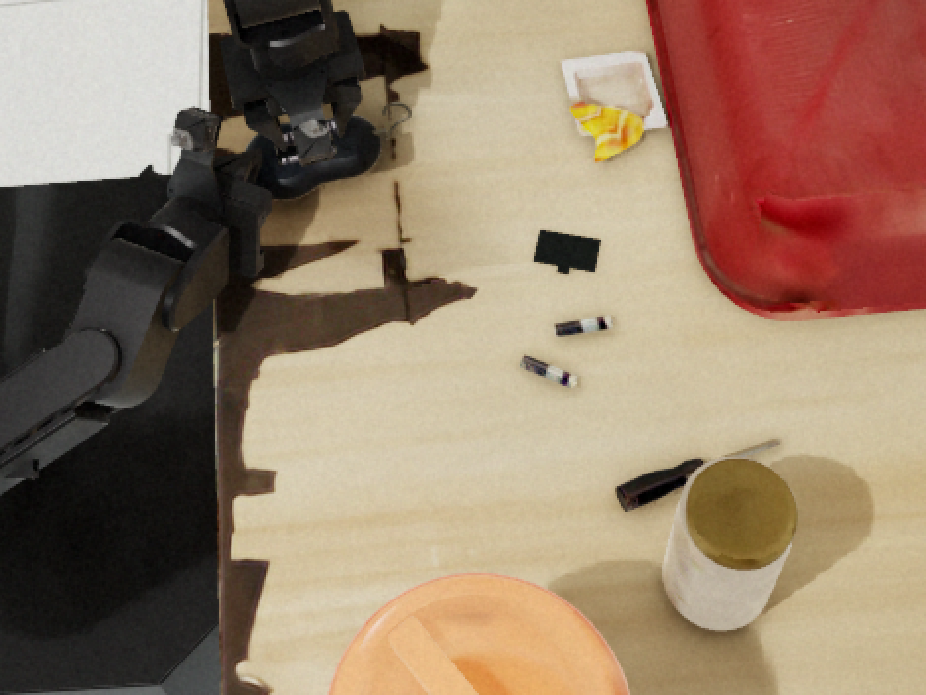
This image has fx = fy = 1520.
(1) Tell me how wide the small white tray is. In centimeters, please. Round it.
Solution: My estimate is 7cm.
